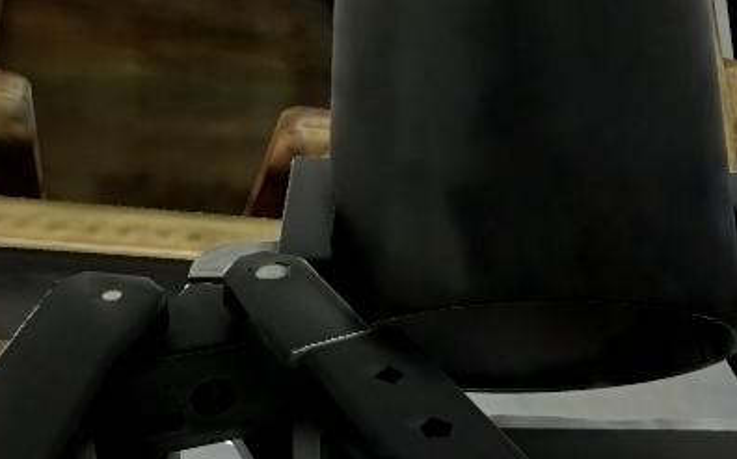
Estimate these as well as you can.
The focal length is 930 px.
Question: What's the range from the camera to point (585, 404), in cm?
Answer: The camera is separated from point (585, 404) by 54.4 cm.

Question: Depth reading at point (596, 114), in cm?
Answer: Relative to the camera, point (596, 114) sits at a depth of 12.3 cm.

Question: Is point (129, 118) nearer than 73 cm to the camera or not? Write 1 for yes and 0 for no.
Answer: 1

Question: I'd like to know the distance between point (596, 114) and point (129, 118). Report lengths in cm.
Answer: The Euclidean distance from point (596, 114) to point (129, 118) measures 28.5 cm.

